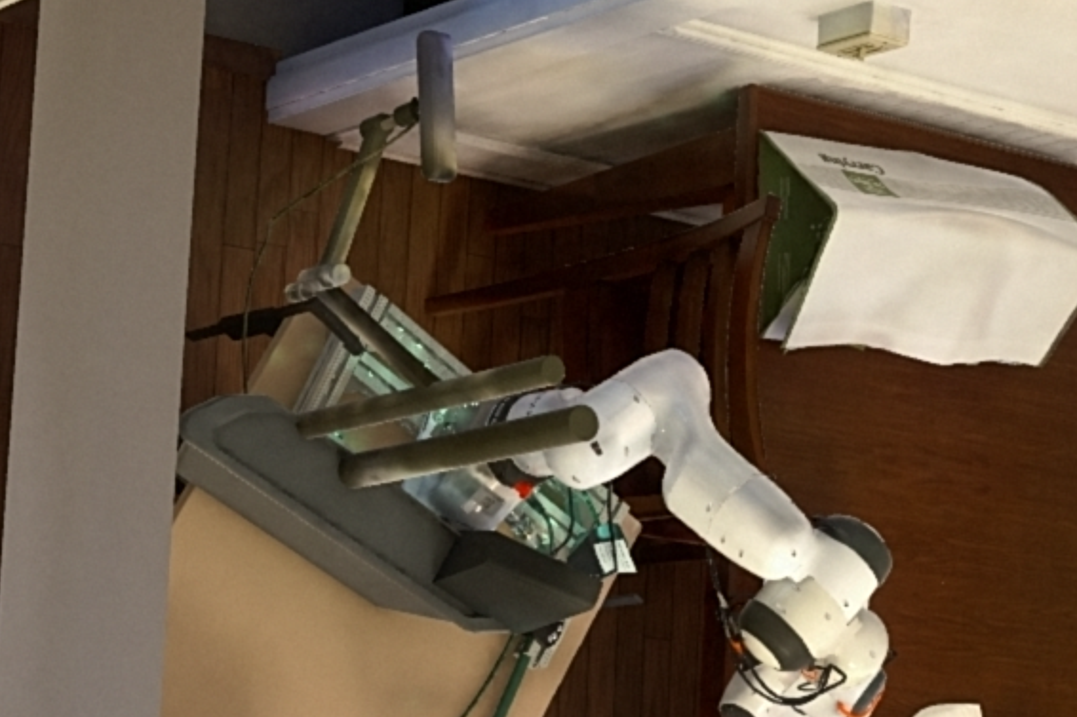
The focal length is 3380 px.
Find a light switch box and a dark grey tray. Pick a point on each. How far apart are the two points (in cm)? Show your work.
Light switch box: at (847, 35), depth ~ 459.1 cm
Dark grey tray: at (337, 539), depth ~ 426.6 cm
Offset in the image plane ~ 95.6 cm
Depth offset = 459.1 - 426.6 = 32.5 cm
Total distance = sqrt(offset in the image plane**2 + depth offset**2) = sqrt(95.6**2 + 32.5**2) = 101.0 cm
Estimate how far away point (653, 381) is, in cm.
426.9
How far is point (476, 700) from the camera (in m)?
4.56
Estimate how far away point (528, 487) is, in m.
4.44
